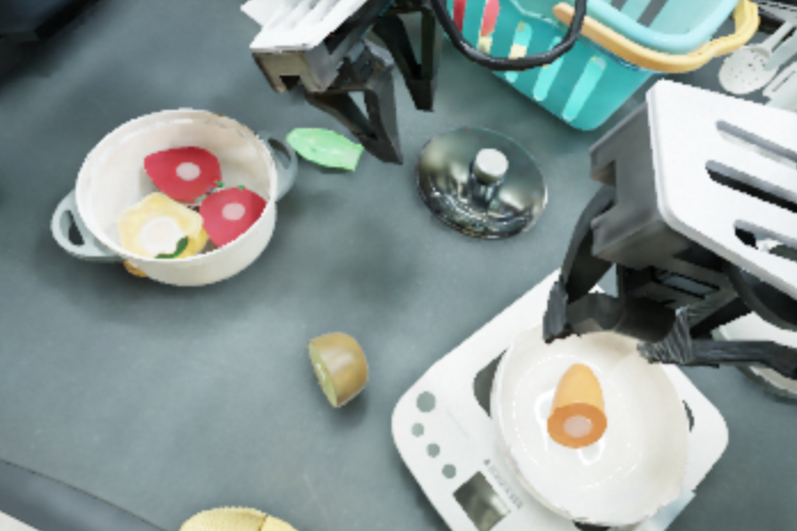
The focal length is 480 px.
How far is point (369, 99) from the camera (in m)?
0.269
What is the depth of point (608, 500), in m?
0.279
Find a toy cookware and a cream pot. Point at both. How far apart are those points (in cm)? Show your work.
Toy cookware: at (482, 197), depth ~ 39.0 cm
Cream pot: at (239, 147), depth ~ 35.0 cm
Gap across the image ~ 18.4 cm
Depth gap = 39.0 - 35.0 = 4.0 cm
Distance = sqrt(gap across the image**2 + depth gap**2) = sqrt(18.4**2 + 4.0**2) = 18.8 cm
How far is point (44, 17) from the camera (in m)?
0.374
